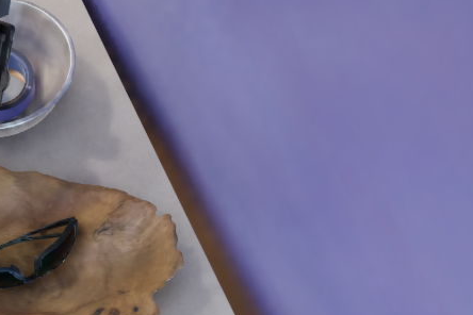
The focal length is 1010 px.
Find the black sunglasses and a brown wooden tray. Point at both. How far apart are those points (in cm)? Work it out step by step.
Black sunglasses: pixel (69, 233), depth ≈ 109.0 cm
Brown wooden tray: pixel (128, 249), depth ≈ 110.6 cm
Offset in the image plane ≈ 6.5 cm
Depth offset = 110.6 − 109.0 = 1.6 cm
Distance = √(offset in the image plane² + depth offset²) = √(6.5² + 1.6²) = 6.7 cm
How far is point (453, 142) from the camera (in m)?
0.62
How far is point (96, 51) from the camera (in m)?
1.28
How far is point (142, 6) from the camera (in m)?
1.14
